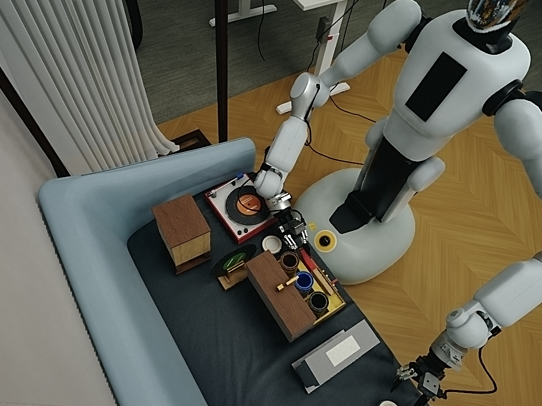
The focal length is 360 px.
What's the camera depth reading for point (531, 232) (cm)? 197.1 centimetres.
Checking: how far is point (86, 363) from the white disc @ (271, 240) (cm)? 73.3 centimetres.
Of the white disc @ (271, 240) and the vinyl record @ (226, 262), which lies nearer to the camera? The vinyl record.
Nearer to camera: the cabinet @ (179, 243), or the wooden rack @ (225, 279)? The cabinet.
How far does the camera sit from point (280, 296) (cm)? 105.1 centimetres.
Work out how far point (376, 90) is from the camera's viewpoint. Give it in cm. 244.4 centimetres.
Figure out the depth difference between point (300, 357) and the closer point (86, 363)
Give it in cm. 40.6 centimetres.
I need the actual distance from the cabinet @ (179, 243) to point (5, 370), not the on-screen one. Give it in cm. 64.8 centimetres.
